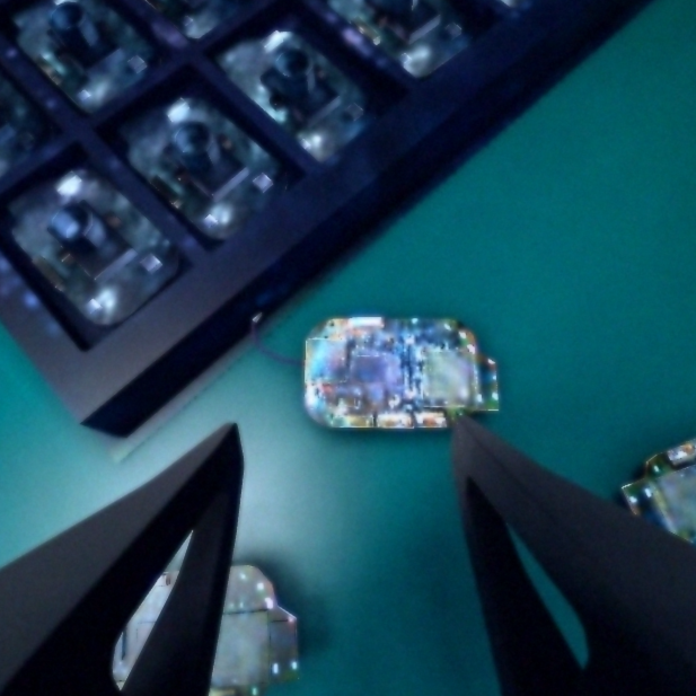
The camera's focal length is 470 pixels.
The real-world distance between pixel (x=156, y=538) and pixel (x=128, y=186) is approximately 140 mm.
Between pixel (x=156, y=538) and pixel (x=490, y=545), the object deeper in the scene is pixel (x=490, y=545).
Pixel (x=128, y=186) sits 167 mm from the camera.
